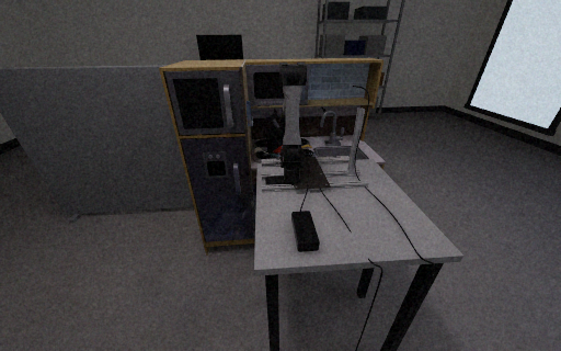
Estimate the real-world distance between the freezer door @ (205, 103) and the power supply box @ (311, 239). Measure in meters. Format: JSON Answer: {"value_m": 0.712}
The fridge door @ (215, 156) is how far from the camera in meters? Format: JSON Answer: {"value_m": 1.078}
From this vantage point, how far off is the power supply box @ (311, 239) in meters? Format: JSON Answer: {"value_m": 0.592}
